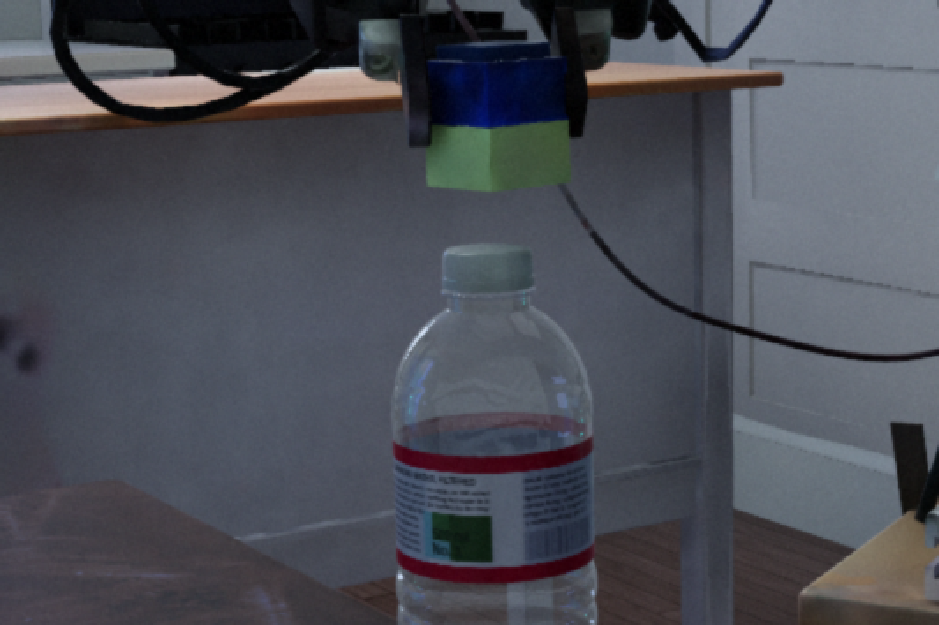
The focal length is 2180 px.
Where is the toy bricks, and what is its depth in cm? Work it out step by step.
Position in the image: (517, 113)
Edge pixels: (498, 40), (498, 191)
Span in pixels = 191 − 40 = 151 px
Physical span ≈ 4.5 cm
Depth = focal length × physical span / span in pixels = 2180 × 4.5 / 151 = 65.0 cm
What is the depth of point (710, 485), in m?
2.50
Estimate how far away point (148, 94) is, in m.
2.21
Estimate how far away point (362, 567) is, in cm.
226.8
